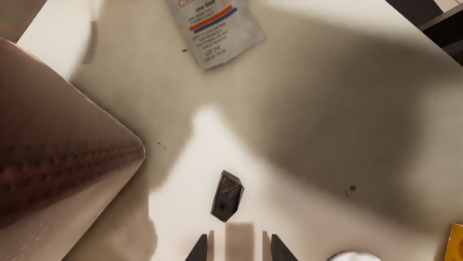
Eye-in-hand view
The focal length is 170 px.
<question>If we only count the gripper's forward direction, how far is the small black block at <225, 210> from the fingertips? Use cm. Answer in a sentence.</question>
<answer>The approach depth from the fingertips to the small black block at <225, 210> is about 3.1 centimetres.</answer>
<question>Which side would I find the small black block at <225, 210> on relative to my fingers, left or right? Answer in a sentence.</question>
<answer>Compared with the jaws, the small black block at <225, 210> is off to the left.</answer>
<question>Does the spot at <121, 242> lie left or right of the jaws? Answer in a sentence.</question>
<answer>The lateral correction needed for the spot at <121, 242> is to the left.</answer>
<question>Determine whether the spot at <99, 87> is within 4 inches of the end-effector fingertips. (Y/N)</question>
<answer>N</answer>
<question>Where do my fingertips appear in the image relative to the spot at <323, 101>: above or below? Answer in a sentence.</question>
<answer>In the image, the fingertips are below the spot at <323, 101>.</answer>
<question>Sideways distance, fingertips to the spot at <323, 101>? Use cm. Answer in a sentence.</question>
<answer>Lining my fingers up with the spot at <323, 101> takes a sideways move of 7.4 centimetres to the right.</answer>
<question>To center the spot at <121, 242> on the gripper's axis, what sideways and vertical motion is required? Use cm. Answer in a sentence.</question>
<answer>The alignment correction needed for the spot at <121, 242> in the gripper frame is 11.6 centimetres to the left and 4.9 centimetres down.</answer>
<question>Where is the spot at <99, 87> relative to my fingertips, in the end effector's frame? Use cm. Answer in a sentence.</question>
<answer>Using the gripper's own axes, the move from the fingertips to the spot at <99, 87> is 13.4 centimetres to the left, 10.1 centimetres up and 7.8 centimetres forward.</answer>
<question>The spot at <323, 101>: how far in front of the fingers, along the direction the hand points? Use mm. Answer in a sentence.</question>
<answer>Depth-wise, along the approach, the spot at <323, 101> lies in front of the fingers by 55 millimetres.</answer>
